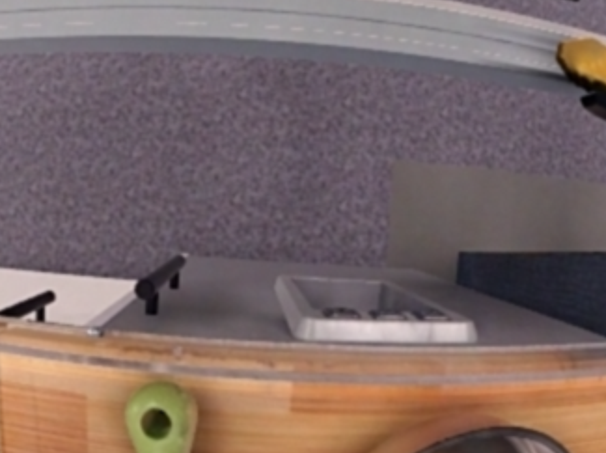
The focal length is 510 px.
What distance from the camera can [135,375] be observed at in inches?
6.29

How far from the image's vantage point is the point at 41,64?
0.712 m

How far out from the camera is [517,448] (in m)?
0.176

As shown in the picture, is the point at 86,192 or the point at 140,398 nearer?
the point at 140,398

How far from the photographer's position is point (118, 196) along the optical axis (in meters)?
0.735

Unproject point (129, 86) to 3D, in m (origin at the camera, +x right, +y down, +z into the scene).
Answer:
(-0.260, -0.215, 0.732)

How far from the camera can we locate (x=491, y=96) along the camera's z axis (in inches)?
31.53

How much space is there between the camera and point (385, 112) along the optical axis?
780 mm

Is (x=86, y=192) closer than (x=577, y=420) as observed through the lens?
No

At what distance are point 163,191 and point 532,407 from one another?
0.650 meters

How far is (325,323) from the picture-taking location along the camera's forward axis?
0.934 ft

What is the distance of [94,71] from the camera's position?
2.375 ft

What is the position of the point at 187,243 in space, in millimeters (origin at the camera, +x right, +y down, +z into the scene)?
(-171, 25, 750)

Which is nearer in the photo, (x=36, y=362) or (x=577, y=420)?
(x=36, y=362)

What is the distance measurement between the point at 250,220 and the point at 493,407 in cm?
60.8

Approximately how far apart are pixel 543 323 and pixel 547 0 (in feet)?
2.317

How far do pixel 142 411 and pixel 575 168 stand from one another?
879 mm
